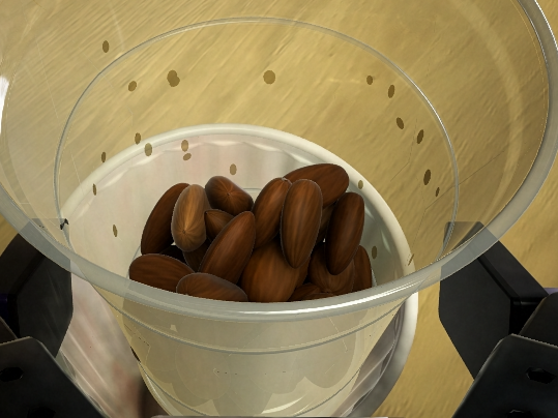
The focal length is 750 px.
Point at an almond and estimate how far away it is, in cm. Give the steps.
Pixel: (287, 205)
Endpoints: (236, 216), (308, 257)
Size in pixels = sqrt((308 - 236)^2 + (257 - 216)^2) = 83 px
Actual size ≈ 2.0 cm
Depth = focal length * actual size / size in pixels = 750 * 2.0 / 83 = 18.1 cm
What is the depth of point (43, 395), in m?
0.07
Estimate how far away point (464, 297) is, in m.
0.14
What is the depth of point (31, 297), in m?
0.12
